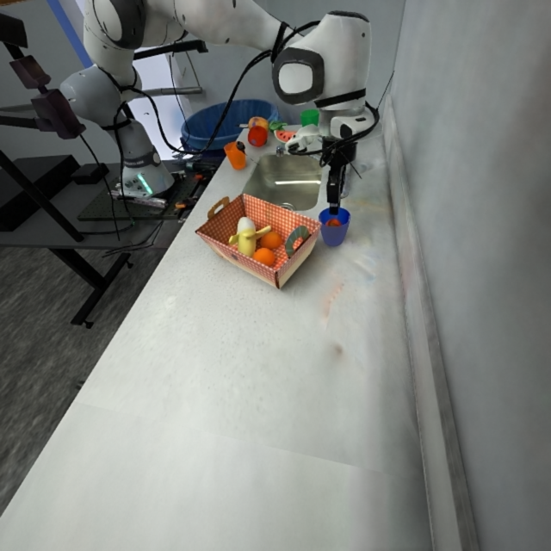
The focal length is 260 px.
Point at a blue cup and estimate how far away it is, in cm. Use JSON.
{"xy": [331, 233], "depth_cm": 62.1}
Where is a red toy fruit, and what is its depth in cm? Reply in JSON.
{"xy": [258, 140], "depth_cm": 106.1}
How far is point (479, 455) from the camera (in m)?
0.268
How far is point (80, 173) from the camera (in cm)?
122.2
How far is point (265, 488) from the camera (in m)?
0.381
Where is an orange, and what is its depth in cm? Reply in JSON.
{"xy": [275, 241], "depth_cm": 66.5}
